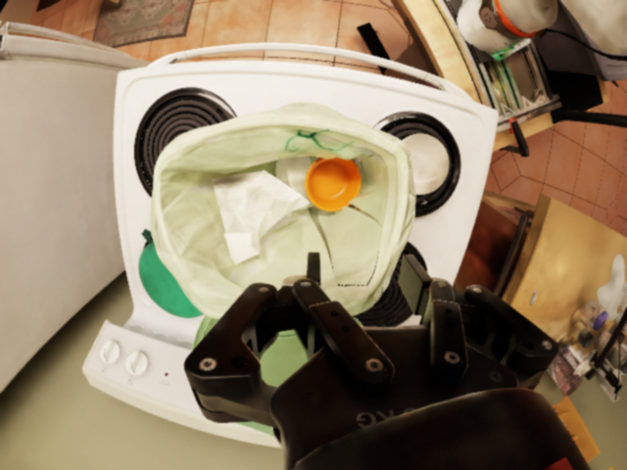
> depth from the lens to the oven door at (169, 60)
0.429 m
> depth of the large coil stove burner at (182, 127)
0.420 m
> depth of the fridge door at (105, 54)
0.485 m
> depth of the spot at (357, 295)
0.268 m
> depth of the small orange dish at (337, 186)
0.371 m
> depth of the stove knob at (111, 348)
0.414 m
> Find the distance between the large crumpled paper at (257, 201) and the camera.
0.331 m
